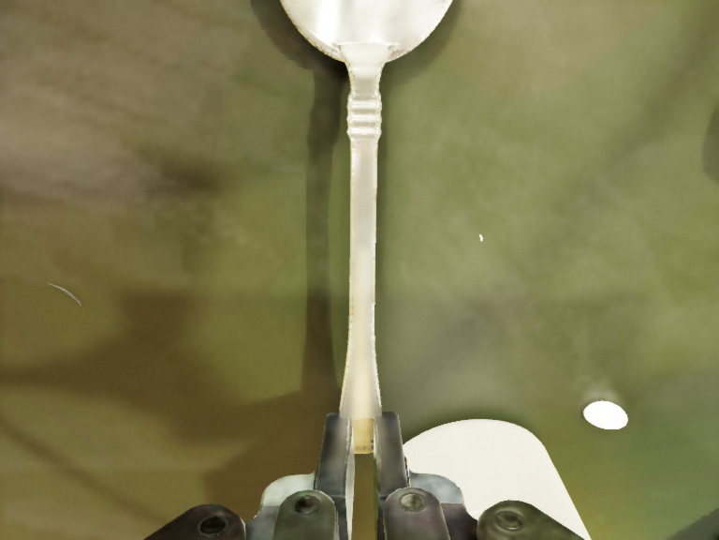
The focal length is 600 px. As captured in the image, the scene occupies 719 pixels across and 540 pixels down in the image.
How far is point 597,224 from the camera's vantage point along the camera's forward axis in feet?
0.51

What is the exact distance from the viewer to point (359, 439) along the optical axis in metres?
0.17

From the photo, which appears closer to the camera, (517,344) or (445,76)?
(445,76)

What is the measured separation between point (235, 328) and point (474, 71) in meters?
0.09

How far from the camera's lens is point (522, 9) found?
12.0 cm

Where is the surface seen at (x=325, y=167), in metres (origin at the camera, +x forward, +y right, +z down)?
(0.138, -0.008, -0.024)

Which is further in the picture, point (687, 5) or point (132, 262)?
point (132, 262)

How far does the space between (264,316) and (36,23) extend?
8.5 cm

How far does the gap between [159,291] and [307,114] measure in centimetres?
6.1

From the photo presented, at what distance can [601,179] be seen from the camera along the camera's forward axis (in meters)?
0.15

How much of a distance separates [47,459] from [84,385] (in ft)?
0.13

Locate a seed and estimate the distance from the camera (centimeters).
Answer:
[601, 418], 20.2 centimeters

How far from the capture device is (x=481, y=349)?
0.591ft

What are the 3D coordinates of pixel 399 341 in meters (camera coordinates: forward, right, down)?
(0.175, 0.012, 0.021)

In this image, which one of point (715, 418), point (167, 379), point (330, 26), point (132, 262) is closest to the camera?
point (330, 26)

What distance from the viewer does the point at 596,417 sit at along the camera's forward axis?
0.20 metres

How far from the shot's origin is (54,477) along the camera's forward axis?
198 mm

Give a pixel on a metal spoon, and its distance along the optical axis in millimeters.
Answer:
[355, 22], 111 millimeters

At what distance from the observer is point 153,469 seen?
7.87 inches
